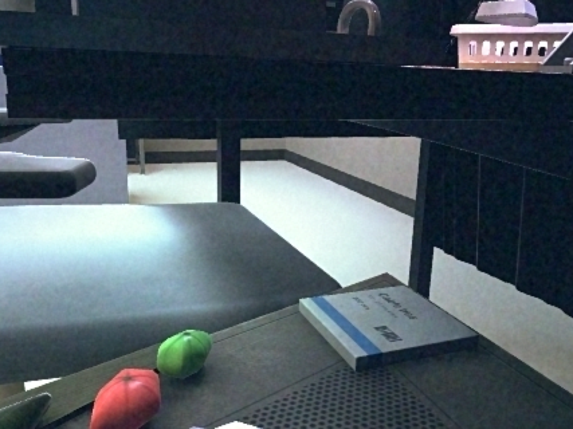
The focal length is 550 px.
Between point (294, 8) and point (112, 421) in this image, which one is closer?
point (294, 8)

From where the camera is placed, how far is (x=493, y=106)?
0.221 meters

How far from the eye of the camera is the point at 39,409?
316 millimetres

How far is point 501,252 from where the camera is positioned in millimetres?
1433

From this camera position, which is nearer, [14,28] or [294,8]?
[14,28]

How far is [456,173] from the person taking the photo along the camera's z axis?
5.163 feet

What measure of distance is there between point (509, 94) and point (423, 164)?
55.53 inches

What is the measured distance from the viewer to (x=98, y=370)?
1.253 ft

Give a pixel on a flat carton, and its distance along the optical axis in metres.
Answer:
(364, 342), 0.413 metres

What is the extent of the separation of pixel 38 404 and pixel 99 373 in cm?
6.4

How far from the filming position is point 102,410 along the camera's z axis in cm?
30.6

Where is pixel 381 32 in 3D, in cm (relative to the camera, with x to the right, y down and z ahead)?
(26.2, -49.9, 150.4)

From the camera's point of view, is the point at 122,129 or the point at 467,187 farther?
the point at 467,187

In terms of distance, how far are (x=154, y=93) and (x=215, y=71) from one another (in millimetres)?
21

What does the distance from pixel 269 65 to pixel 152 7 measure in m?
0.045

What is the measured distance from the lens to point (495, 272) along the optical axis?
1456 mm

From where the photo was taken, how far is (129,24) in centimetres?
14.4

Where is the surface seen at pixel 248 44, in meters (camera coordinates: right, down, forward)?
(-0.011, -0.048, 0.156)
